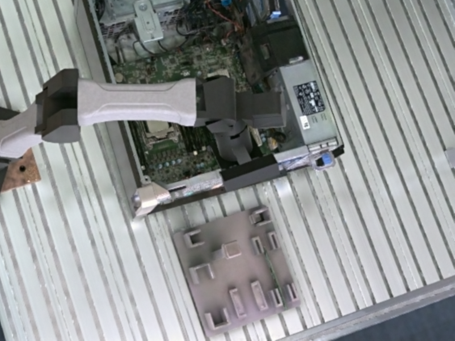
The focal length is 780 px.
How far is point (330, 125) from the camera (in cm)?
151.8
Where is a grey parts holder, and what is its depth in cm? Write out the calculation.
Pixel: (239, 239)
Endpoints: (219, 219), (254, 321)
Apparent span = √((254 - 219)² + (321 - 219)²) = 108 px
True span ≈ 21.8 cm
Depth = focal length · true span / apparent span = 780 · 21.8 / 108 = 157.4 cm
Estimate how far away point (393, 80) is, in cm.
174.0
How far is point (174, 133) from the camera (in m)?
1.621
